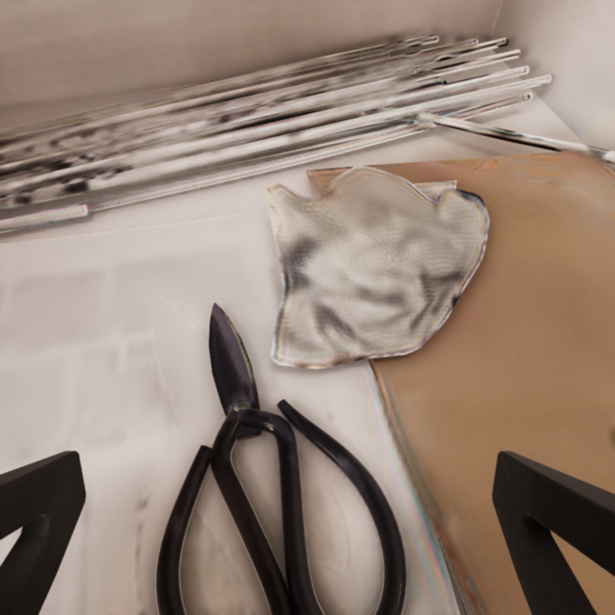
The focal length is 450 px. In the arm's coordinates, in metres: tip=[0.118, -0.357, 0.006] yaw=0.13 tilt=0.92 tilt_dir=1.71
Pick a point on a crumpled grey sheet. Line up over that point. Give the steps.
Crumpled grey sheet: pixel (355, 253)
Spot straight below the gripper: (295, 527)
Offset right in the image ≈ 0.025 m
Offset up in the image ≈ 0.106 m
Image right, in the arm's axes = (cos(yaw), sin(yaw)) = (cos(0.13), sin(0.13)) = (0.992, 0.130)
Image up, in the arm's axes = (-sin(yaw), cos(yaw)) = (-0.130, 0.992)
Move = offset right * image right + offset up * image up = 0.025 * (0.992, 0.130) + 0.106 * (-0.130, 0.992) = (0.011, 0.108) m
New position = tip + move = (0.118, -0.357) + (0.011, 0.108) = (0.129, -0.249) m
Distance to move = sqrt(0.011^2 + 0.108^2) = 0.109 m
Lined up before the move (within 0.02 m)? 0.109 >= 0.02, so no
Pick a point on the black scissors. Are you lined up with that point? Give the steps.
Black scissors: pixel (230, 393)
Spot straight below the gripper: (295, 527)
Offset right in the image ≈ -0.030 m
Offset up in the image ≈ 0.055 m
Image right, in the arm's axes = (cos(yaw), sin(yaw)) = (cos(0.13), sin(0.13)) = (0.992, 0.130)
Image up, in the arm's axes = (-sin(yaw), cos(yaw)) = (-0.130, 0.992)
Move = offset right * image right + offset up * image up = -0.030 * (0.992, 0.130) + 0.055 * (-0.130, 0.992) = (-0.037, 0.051) m
New position = tip + move = (0.118, -0.357) + (-0.037, 0.051) = (0.081, -0.306) m
Distance to move = sqrt((-0.037)^2 + 0.051^2) = 0.063 m
Lined up (within 0.02 m)? 0.063 >= 0.02, so no
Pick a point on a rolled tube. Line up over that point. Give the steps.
Rolled tube: pixel (223, 155)
Spot straight below the gripper: (295, 527)
Offset right in the image ≈ -0.052 m
Offset up in the image ≈ 0.223 m
Image right, in the arm's axes = (cos(yaw), sin(yaw)) = (cos(0.13), sin(0.13)) = (0.992, 0.130)
Image up, in the arm's axes = (-sin(yaw), cos(yaw)) = (-0.130, 0.992)
Move = offset right * image right + offset up * image up = -0.052 * (0.992, 0.130) + 0.223 * (-0.130, 0.992) = (-0.081, 0.214) m
New position = tip + move = (0.118, -0.357) + (-0.081, 0.214) = (0.037, -0.143) m
Distance to move = sqrt((-0.081)^2 + 0.214^2) = 0.229 m
Lined up before the move (within 0.02 m)? 0.229 >= 0.02, so no
